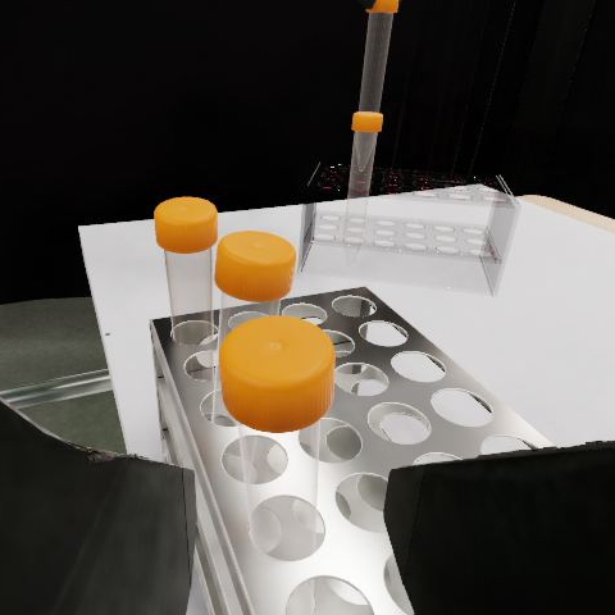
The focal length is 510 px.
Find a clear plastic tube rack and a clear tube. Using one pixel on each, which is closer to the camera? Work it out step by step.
Clear plastic tube rack: at (409, 264), depth ≈ 43.0 cm
Clear tube: at (363, 164), depth ≈ 37.3 cm
Depths: 37.3 < 43.0
Closer to the camera: clear tube
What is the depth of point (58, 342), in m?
1.556
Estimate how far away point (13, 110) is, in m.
1.125
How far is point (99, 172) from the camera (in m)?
1.247
